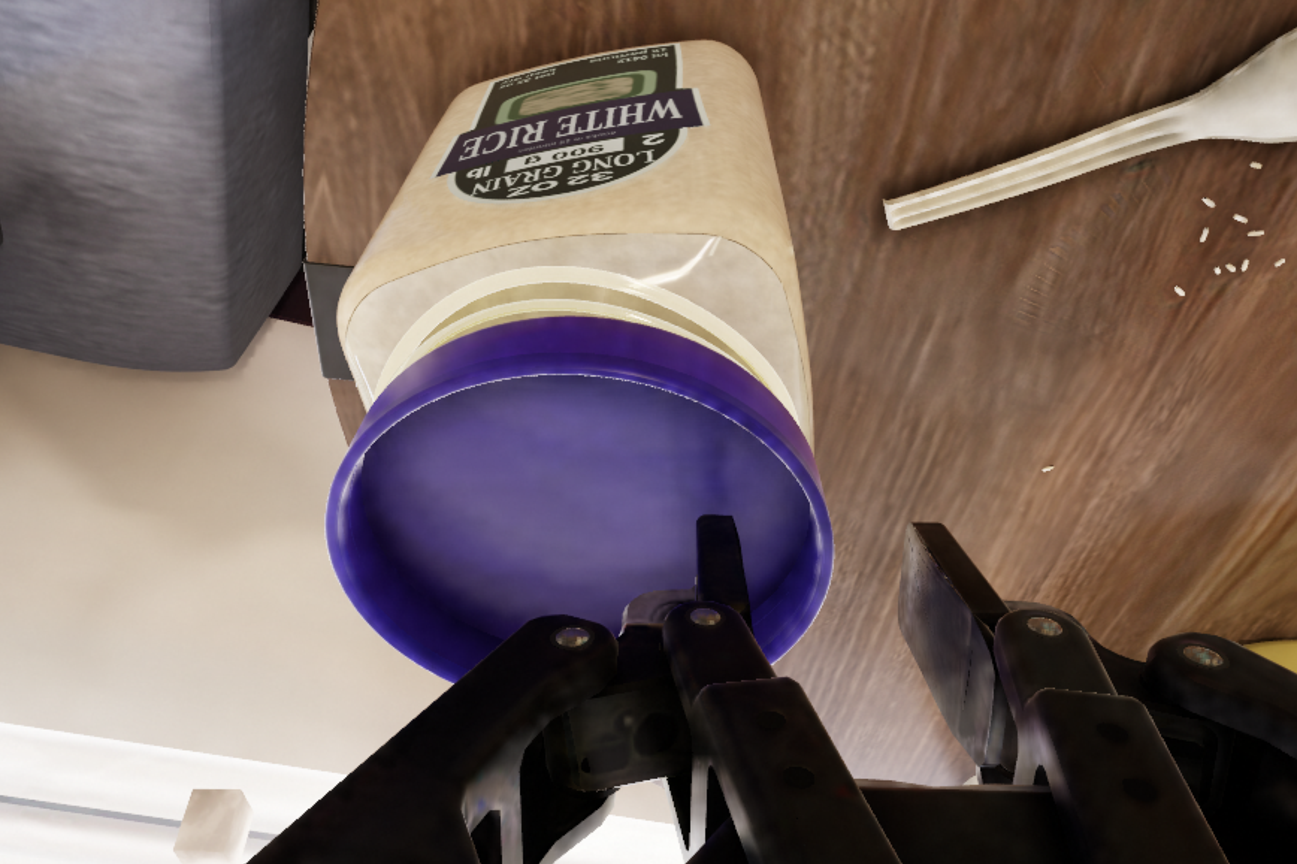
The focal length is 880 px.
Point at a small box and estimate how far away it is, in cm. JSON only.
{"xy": [203, 828], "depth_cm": 87.7}
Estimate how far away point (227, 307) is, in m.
1.116
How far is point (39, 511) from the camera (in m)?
1.034
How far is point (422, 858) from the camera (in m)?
0.080
